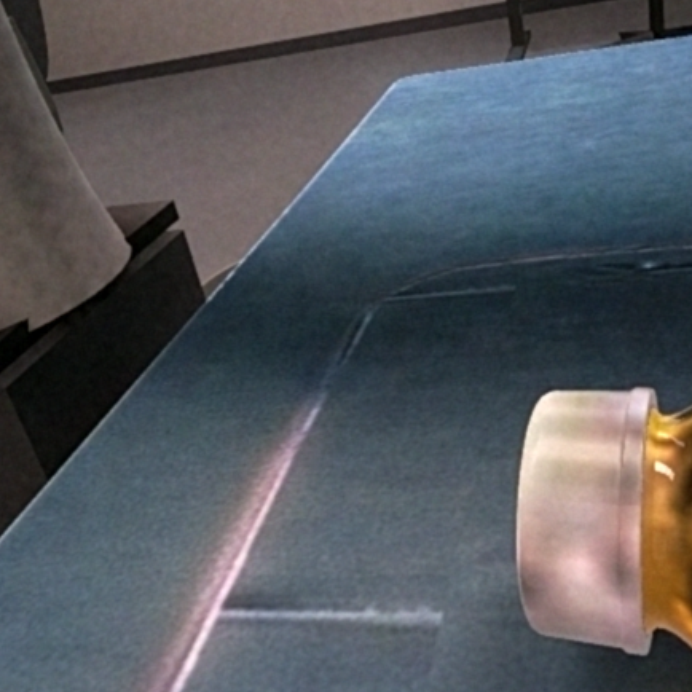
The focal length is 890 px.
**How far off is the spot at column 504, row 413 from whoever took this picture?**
9.0 inches from the camera.

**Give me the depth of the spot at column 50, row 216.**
It's about 13.7 inches away.

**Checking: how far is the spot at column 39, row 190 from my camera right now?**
Around 13.6 inches.

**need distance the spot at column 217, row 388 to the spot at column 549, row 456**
Approximately 6.4 inches.

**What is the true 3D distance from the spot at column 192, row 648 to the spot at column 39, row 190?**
About 8.7 inches apart.

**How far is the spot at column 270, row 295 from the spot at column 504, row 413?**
I get 5.0 inches.

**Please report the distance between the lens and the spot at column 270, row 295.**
Around 12.9 inches.

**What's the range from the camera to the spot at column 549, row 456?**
Estimated at 5.0 inches.

